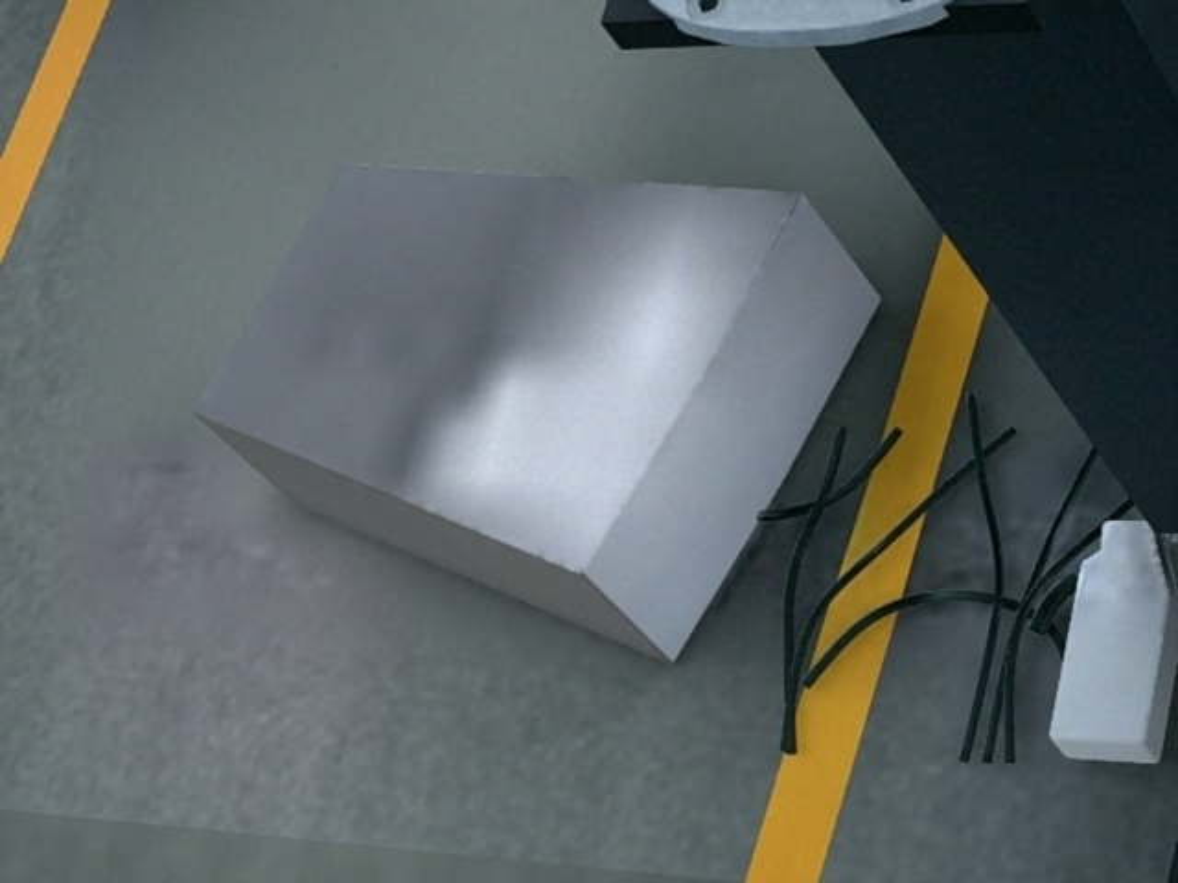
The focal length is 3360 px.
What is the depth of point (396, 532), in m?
2.17
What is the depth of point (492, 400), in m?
2.07
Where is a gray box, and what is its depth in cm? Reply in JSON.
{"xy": [485, 433], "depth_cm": 205.7}
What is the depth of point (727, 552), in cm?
207.8
